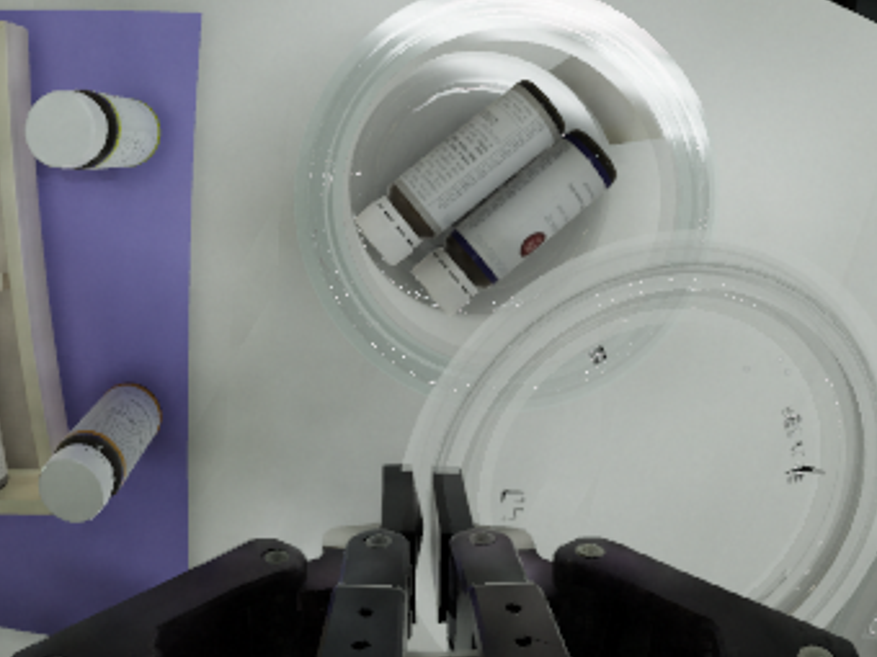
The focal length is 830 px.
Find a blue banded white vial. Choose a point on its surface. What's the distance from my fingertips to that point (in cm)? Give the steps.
Where the fingertips would meet: at (425, 503), depth ≈ 19.2 cm
Blue banded white vial: at (524, 220), depth ≈ 27.8 cm
Forward = object depth − fingertip depth = 27.8 − 19.2 = 8.6 cm
Right of the fingertips ≈ 3.7 cm
Down from the fingertips ≈ -7.2 cm
Total distance = √(forward² + right² + down²) = √(8.6² + 3.7² + (-7.2)²) = 11.8 cm
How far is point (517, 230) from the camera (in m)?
0.28
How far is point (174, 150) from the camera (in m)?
0.29
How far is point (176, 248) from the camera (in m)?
0.30
